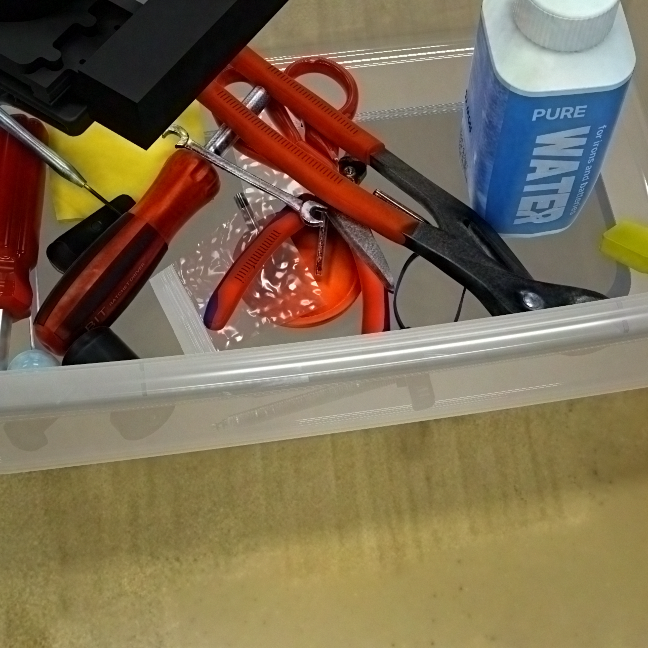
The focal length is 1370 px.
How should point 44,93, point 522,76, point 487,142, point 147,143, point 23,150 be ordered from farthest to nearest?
point 23,150 → point 487,142 → point 522,76 → point 44,93 → point 147,143

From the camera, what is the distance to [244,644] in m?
0.56

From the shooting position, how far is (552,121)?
559 mm

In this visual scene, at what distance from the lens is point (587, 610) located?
56.6 centimetres

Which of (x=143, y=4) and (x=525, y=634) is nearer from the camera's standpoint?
(x=143, y=4)

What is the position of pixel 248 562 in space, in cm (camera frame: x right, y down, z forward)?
(-3.2, 10.0, 57.4)

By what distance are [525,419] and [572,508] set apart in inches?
1.76

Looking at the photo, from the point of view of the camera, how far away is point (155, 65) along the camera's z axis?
0.45 m

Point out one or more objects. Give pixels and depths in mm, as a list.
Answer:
- side cutter (281, 230): 622 mm
- small wrench (306, 206): 626 mm
- red handled pliers (503, 289): 608 mm

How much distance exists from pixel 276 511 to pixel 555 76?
215mm

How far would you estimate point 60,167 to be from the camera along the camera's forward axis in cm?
63.4

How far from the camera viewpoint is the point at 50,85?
1.620 feet

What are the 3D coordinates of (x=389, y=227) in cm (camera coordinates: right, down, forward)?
(2.9, -4.4, 61.6)

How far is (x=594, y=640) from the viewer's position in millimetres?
560

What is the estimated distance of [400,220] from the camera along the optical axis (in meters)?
0.62

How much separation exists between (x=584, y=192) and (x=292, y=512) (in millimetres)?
193

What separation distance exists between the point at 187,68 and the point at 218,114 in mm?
180

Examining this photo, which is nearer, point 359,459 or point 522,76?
point 522,76
